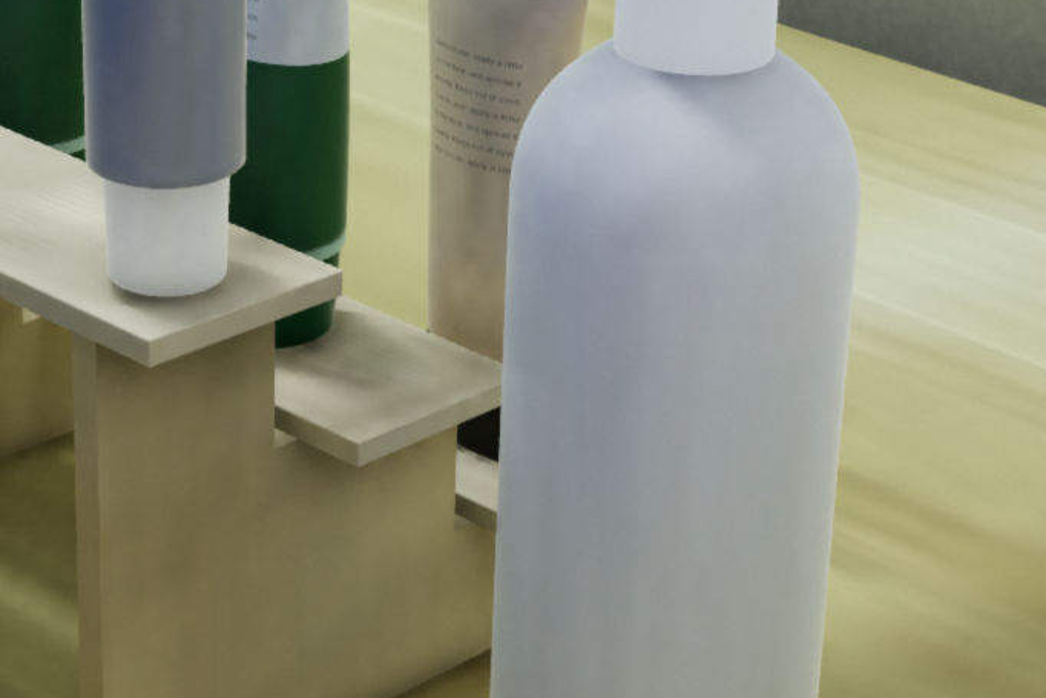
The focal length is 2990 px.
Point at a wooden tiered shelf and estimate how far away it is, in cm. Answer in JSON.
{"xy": [371, 577], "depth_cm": 64.1}
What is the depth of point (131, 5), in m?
0.537
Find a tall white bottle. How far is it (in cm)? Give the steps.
Pixel: (671, 387)
Edges: (497, 505), (832, 524)
Span in the image = √((832 − 497)² + (524 − 505)²) = 336 px
Real span ≈ 6.2 cm
Depth = focal length × real span / span in the image = 2990 × 6.2 / 336 = 55.2 cm
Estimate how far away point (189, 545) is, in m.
0.595
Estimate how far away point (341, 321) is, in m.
0.652
